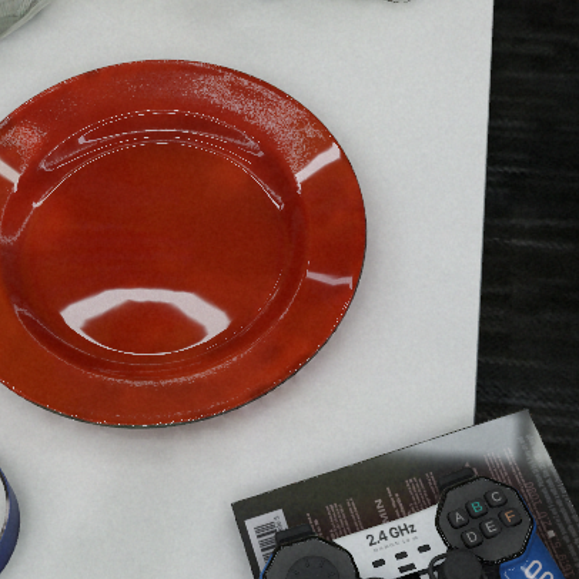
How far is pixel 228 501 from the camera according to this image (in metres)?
0.701

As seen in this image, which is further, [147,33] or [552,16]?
[552,16]

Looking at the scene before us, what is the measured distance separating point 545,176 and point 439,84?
0.884 meters

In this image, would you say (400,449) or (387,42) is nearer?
(400,449)

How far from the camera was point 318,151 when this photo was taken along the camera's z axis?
2.575ft

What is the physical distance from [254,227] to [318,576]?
0.239 meters

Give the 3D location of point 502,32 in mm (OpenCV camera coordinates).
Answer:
(304, -367, 1807)

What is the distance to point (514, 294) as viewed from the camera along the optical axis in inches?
63.02

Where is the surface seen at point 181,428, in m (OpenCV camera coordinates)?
(-0.061, 0.079, 0.722)

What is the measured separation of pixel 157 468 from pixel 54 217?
18.0cm

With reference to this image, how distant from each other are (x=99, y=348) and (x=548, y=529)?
0.891 ft

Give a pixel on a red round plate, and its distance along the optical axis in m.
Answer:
(194,283), 0.761 m

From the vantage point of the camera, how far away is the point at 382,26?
86.0cm

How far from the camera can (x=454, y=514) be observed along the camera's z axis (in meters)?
0.638

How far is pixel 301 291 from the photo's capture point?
744mm

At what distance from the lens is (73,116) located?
0.806 metres

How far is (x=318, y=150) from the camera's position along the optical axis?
0.785m

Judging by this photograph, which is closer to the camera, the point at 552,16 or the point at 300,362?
the point at 300,362
